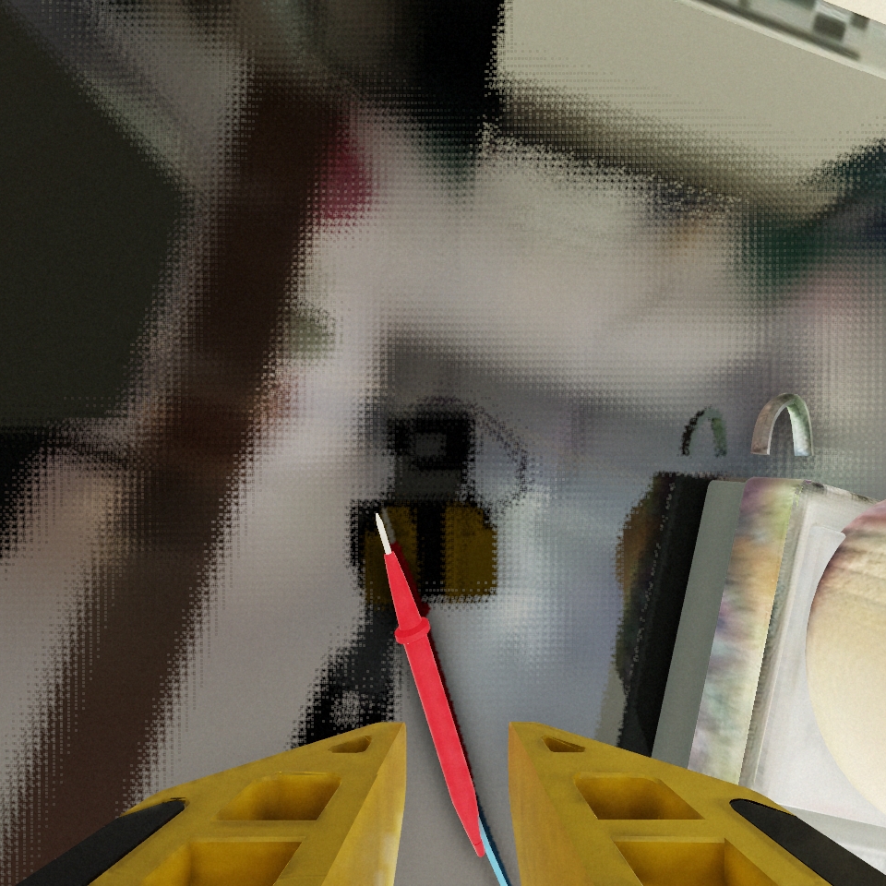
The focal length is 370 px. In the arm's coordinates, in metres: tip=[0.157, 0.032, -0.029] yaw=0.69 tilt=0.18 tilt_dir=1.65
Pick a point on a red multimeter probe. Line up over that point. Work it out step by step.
Red multimeter probe: at (448, 737)
Where the gripper would land: (439, 637)
Error right in the picture ≈ 0.003 m
Error up in the picture ≈ -0.027 m
Picture right, in the arm's axes = (cos(yaw), sin(yaw)) = (cos(0.69), sin(0.69)) = (0.771, 0.637)
Picture up, in the arm's axes = (-sin(yaw), cos(yaw)) = (-0.637, 0.771)
Move = error right * picture right + error up * picture up = 0.003 * (0.771, 0.637) + (-0.027) * (-0.637, 0.771) = (0.020, -0.019) m
Goal = tip + move = (0.157, 0.032) + (0.020, -0.019) = (0.177, 0.013) m
Length of the move = sqrt(0.020^2 + (-0.019)^2) = 0.028 m
Already lined up (within 0.02 m)? 0.028 >= 0.02, so no
